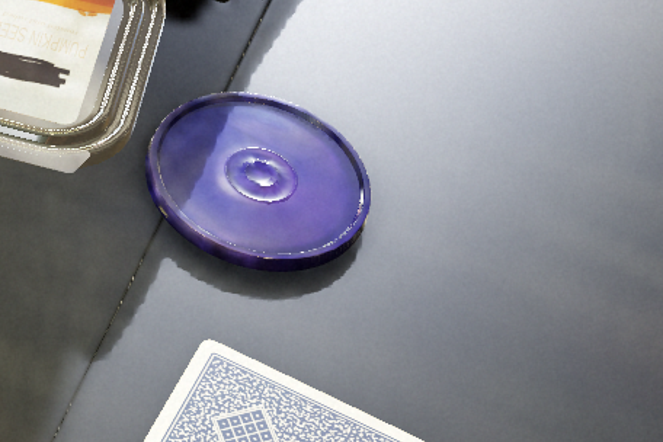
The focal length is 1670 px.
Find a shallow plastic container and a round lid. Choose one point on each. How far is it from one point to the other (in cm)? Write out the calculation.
Shallow plastic container: at (51, 25), depth ≈ 67.0 cm
Round lid: at (208, 189), depth ≈ 63.4 cm
Offset across the image ≈ 9.5 cm
Depth offset = 67.0 − 63.4 = 3.6 cm
Straight-line distance = √(offset across the image² + depth offset²) = √(9.5² + 3.6²) = 10.2 cm
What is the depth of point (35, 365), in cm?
57.0
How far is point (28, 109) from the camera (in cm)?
63.8
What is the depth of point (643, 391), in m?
0.634
